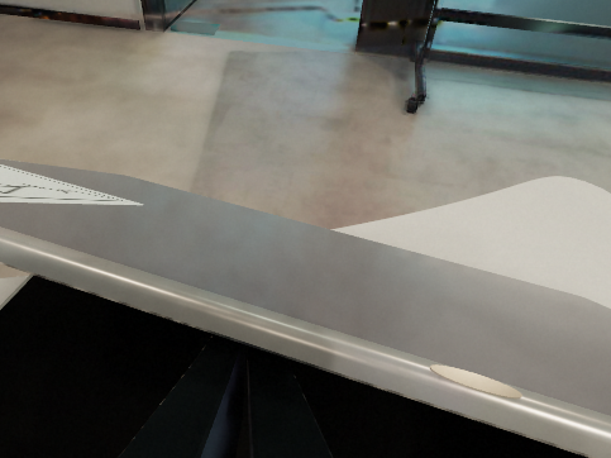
Between the surface at <450, 133> and the surface at <333, 342>, the more distant from the lens is the surface at <450, 133>.
The image puts the surface at <571, 134> at a depth of 68 inches.
The camera is separated from the surface at <266, 391> by 3 inches.
Along the camera's viewing axis, the surface at <147, 366> is 9 inches out.
